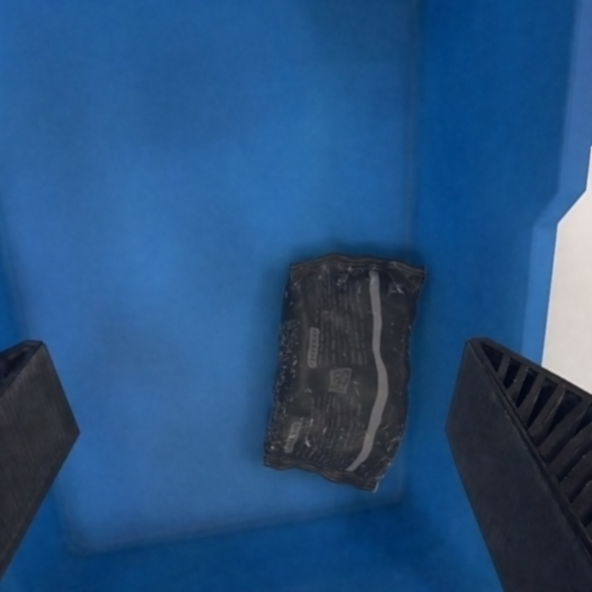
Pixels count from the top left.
In the gripper's forward direction, the gap from the tips to the black packet measures 2.9 in.
For alignment with the black packet, the direction of travel is right.
Along the gripper's pointing direction, point [466, 273] lies ahead of the fingertips by 3.3 in.
In the pointing direction, the distance still to close between the jaws and point [58, 512] is 2.0 in.
